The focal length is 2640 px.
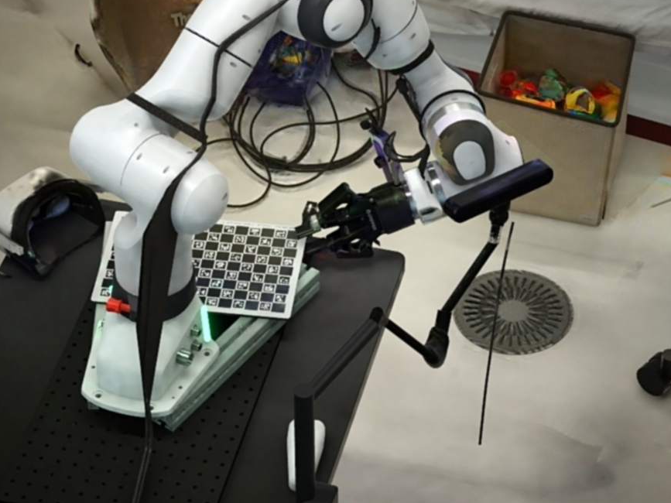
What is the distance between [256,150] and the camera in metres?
5.35

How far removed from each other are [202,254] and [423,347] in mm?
415

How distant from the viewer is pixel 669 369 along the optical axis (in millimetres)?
4830

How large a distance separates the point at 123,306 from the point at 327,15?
513 millimetres

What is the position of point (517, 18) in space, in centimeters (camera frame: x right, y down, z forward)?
(36.3, -46.6, 526.2)

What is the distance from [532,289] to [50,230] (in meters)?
1.28

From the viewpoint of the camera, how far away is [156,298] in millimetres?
3617

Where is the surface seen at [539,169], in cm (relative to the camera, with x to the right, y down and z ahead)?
(29.6, -12.0, 382.5)

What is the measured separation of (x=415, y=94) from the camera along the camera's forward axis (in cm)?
399.0

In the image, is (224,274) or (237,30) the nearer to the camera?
(237,30)

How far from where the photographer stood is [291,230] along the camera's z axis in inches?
159.14

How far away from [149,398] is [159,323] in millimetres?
120

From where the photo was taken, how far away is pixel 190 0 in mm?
5236

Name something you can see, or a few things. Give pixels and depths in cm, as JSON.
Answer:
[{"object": "vr headset", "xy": [39, 218], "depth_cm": 409.6}]

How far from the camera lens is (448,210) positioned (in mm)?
3780

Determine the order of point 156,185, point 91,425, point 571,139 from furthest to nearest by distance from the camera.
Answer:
point 571,139, point 91,425, point 156,185

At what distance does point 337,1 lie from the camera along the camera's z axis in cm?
359.9

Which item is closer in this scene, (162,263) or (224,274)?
(162,263)
